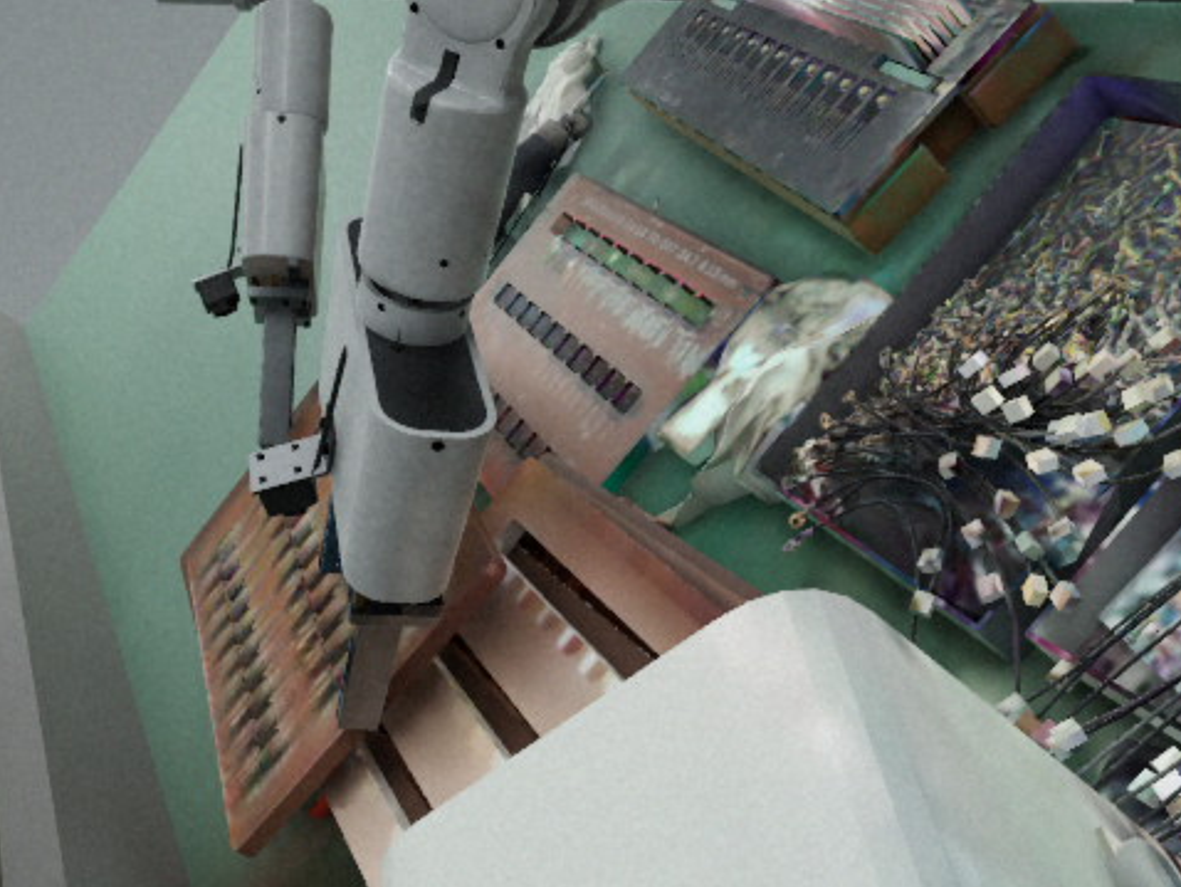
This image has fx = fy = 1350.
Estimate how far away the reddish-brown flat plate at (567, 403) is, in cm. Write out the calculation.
Real size ≈ 15.4 cm
Edges: (525, 422), (682, 224)
Size in pixels = √((682 - 525)² + (422 - 224)²) = 253 px
Distance = focal length · real size / size in pixels = 1350 · 15.4 / 253 = 82.2 cm
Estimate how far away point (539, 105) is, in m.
1.079
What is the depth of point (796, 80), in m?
0.770
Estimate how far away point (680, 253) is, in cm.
81.5
